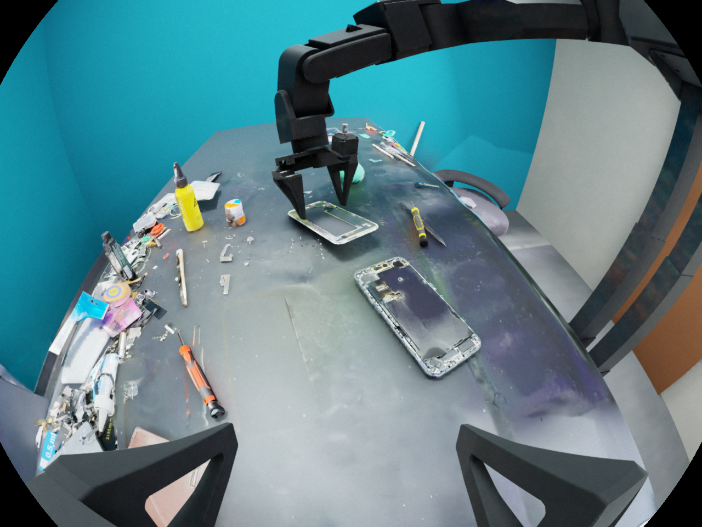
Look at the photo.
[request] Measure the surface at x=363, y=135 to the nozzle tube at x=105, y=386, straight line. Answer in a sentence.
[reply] It comes to 945 mm.
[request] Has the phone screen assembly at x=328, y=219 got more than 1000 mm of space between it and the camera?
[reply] no
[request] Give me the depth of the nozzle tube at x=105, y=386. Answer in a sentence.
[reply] It's 193 mm away.
